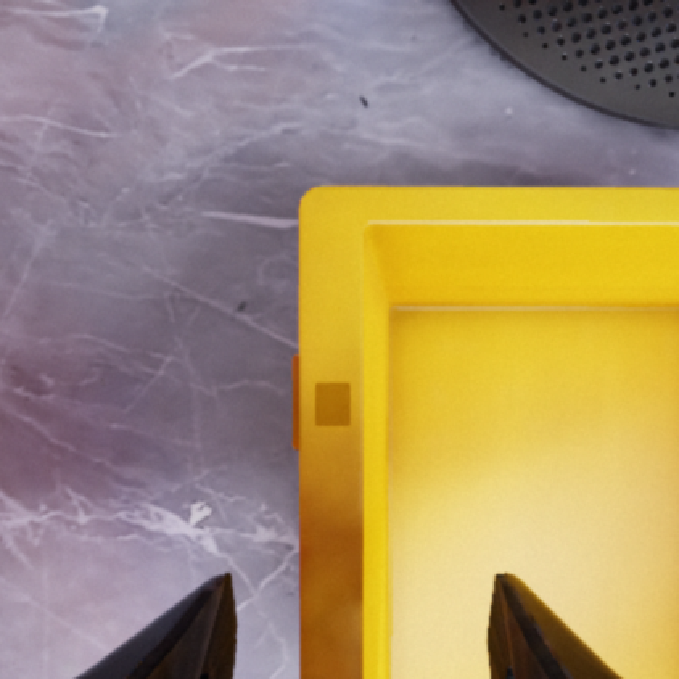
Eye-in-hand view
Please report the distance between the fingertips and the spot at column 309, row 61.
roughly 15.2 centimeters
